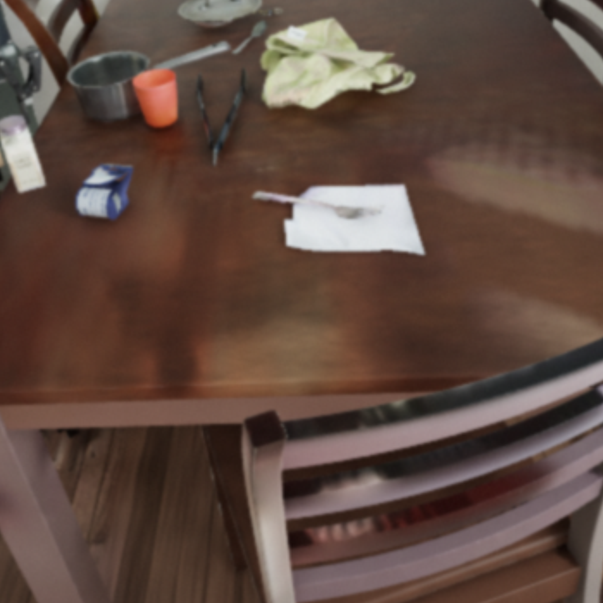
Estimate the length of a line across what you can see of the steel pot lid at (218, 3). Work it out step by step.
True span ≈ 19.2 cm
Opposite edges: (182, 3), (261, 3)
Span in the image = 261 − 182 = 79 px
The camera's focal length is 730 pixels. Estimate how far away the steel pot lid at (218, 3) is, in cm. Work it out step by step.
Distance from the camera = focal length × true span / span in the image = 730 × 19.2 / 79 = 177.4 cm
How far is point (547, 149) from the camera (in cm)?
108.7
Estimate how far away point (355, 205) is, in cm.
103.2
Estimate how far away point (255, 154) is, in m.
1.190
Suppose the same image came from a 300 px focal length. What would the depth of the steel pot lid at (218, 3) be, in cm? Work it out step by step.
Distance from the camera = focal length × true span / span in the image = 300 × 19.2 / 79 = 72.9 cm
